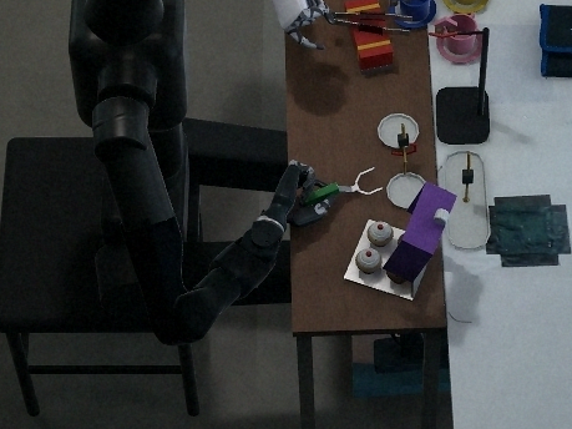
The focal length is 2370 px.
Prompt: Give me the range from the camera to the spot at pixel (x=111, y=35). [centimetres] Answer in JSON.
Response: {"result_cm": 404}

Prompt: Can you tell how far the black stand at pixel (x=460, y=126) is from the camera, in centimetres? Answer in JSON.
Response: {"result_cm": 445}

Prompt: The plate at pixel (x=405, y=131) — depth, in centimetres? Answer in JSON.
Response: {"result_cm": 446}

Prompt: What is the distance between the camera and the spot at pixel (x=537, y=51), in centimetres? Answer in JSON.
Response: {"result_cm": 455}

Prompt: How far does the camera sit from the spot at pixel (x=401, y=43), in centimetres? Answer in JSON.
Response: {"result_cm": 456}

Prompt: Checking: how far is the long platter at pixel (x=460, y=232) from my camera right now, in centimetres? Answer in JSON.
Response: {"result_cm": 434}

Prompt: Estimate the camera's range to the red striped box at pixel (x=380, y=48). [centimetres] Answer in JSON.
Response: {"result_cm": 449}

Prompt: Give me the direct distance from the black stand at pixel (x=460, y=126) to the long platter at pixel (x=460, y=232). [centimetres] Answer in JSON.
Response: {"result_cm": 23}

